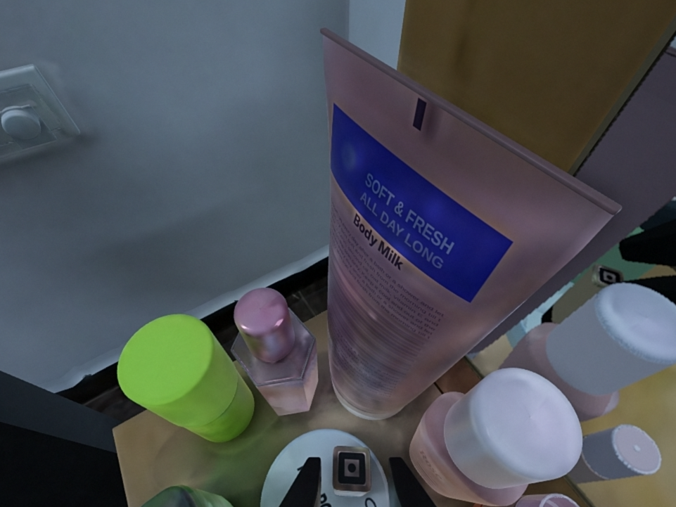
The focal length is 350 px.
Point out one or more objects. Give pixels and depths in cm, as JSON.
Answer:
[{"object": "pink lotion tube", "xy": [496, 217], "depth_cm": 6.9}]

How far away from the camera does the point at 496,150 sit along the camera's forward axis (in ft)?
0.204

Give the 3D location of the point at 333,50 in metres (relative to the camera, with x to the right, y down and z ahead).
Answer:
(-0.001, -0.050, 0.087)

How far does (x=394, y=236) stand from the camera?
0.303 ft

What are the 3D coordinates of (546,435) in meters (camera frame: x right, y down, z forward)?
(0.054, 0.047, 0.091)

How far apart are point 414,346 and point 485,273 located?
0.041 m

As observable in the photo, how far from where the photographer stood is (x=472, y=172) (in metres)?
0.069

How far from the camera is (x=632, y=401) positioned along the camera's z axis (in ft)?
0.316

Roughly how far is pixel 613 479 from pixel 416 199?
0.118 meters

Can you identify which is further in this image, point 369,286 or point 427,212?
point 369,286

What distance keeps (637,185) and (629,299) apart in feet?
0.095

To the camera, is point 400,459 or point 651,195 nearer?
point 651,195

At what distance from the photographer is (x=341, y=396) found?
186 mm

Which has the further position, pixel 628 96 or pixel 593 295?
pixel 593 295

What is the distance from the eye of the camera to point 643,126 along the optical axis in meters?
0.067

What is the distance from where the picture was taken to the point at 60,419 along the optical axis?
49.5 cm

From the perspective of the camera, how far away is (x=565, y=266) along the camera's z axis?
0.315 ft

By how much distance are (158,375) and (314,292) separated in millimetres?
834
